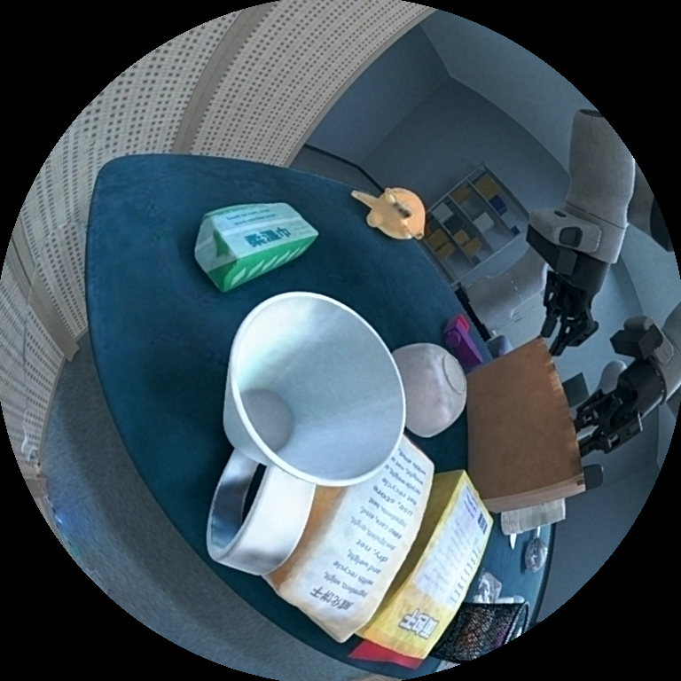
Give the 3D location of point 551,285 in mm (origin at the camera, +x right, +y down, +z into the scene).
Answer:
(329, -86, 260)

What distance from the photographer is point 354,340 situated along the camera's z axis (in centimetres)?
12.3

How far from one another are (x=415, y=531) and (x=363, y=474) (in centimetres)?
8.3

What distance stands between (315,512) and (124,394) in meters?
0.131

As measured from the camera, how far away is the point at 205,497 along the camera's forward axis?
10.6cm

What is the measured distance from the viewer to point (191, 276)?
169 millimetres

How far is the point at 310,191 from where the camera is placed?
384mm

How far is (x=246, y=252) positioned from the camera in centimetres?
15.8

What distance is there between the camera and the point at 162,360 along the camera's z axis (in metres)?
0.128

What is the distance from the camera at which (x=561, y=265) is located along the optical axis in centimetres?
16.4

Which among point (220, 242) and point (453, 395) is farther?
point (453, 395)

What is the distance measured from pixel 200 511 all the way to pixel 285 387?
0.102 meters

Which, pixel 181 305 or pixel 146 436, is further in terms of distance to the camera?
pixel 181 305

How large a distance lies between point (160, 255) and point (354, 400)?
0.197 m

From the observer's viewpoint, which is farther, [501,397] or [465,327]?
[465,327]

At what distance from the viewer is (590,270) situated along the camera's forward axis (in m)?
0.157

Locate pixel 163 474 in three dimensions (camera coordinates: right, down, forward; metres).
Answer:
(-0.104, 0.079, 0.097)
